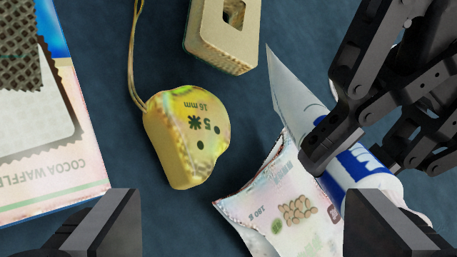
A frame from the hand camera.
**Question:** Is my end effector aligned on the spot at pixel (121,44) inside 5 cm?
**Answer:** no

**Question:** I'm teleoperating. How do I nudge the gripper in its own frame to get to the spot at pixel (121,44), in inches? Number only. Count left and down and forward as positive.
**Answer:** [+3.7, -1.6, +11.7]

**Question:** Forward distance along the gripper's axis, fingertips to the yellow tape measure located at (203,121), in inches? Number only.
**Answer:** 10.5

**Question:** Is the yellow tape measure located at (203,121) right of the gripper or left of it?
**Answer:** left

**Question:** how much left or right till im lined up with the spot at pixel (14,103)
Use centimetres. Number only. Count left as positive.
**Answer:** +12.8

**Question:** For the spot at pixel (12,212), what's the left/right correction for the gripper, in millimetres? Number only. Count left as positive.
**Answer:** +121

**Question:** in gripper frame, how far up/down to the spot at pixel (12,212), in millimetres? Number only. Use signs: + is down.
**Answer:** +47

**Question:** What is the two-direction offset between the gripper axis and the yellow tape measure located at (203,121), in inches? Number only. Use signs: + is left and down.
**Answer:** [+0.9, +0.8]

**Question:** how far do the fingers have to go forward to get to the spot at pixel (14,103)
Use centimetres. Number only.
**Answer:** 16.1

